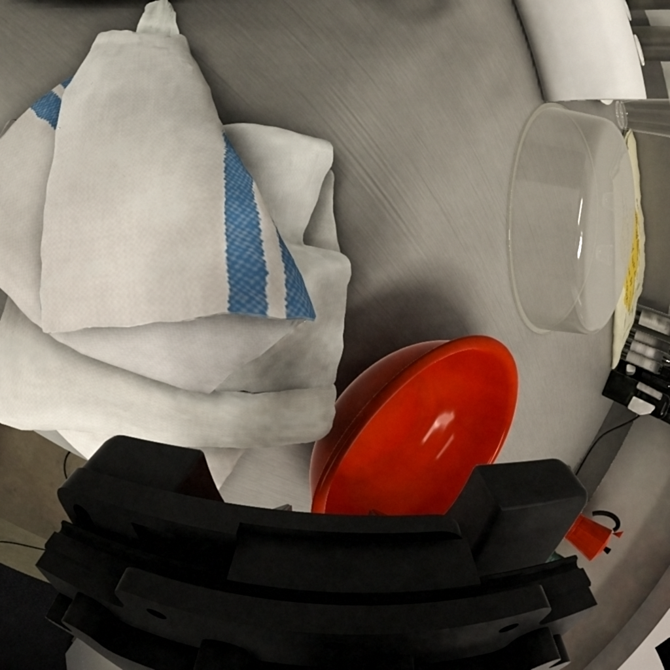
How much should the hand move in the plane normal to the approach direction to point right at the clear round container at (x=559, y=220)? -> Right: 0.172 m, up: 0.143 m.
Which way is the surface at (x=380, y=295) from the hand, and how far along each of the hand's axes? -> Right: 0.027 m, up: 0.086 m, forward: 0.087 m.
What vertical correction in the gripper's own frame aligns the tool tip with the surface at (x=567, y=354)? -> Down: 0.030 m.
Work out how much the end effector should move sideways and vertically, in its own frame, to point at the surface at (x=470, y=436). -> Right: 0.107 m, down: 0.027 m.
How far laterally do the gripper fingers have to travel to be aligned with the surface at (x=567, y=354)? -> Right: 0.331 m.
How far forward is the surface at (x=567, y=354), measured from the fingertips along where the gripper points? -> ~0.271 m.
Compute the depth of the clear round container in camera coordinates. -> ~0.207 m.
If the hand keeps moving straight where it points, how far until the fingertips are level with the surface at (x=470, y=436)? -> ~0.097 m.
